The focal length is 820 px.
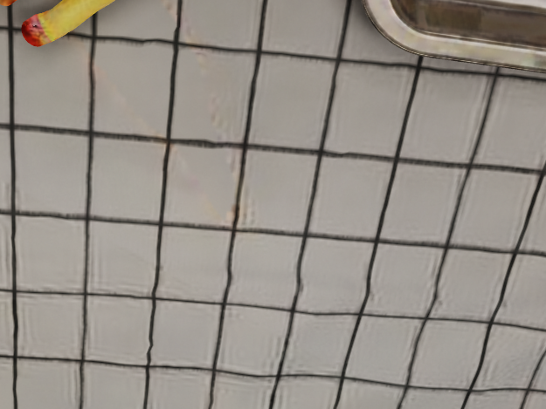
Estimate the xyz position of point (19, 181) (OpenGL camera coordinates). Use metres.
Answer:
(-0.127, 0.012, -0.405)

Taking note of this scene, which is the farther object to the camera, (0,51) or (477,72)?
(477,72)

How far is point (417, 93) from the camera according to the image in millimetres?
403

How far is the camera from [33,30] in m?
0.354

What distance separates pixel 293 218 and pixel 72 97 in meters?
0.129

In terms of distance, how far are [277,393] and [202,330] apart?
2.54 inches

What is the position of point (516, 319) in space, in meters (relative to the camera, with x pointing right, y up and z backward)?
(0.137, -0.065, -0.471)

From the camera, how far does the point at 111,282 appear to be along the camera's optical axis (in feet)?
1.430

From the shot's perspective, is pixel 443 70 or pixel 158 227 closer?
pixel 443 70

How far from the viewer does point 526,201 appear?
436mm

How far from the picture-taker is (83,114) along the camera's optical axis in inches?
15.42

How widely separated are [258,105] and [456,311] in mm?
168

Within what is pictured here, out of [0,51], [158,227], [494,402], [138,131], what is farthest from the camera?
[494,402]

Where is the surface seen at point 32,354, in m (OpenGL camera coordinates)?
(-0.136, -0.085, -0.453)

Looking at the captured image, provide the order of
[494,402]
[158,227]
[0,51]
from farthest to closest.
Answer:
[494,402]
[158,227]
[0,51]

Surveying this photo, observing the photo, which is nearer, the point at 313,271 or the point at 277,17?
the point at 277,17

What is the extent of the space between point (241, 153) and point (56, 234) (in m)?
0.106

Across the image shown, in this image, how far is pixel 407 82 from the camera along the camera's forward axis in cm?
40.0

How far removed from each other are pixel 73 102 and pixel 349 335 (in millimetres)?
201

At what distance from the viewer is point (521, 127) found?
1.360ft

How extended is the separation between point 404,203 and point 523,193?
61mm

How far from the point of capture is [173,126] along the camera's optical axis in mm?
399

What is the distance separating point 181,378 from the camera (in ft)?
1.540
